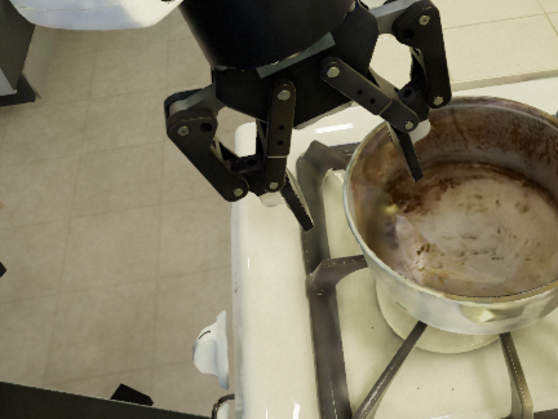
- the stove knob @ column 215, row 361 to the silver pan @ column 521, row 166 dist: 27cm
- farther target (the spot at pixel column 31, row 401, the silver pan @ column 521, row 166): The spot at pixel column 31, row 401
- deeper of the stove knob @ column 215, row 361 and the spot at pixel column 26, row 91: The spot at pixel column 26, row 91
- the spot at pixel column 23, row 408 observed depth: 86cm
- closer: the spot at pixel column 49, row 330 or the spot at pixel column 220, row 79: The spot at pixel column 220, row 79
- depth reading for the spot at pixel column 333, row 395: 42cm
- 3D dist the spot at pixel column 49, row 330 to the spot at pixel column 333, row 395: 132cm
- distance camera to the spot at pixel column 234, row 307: 59cm
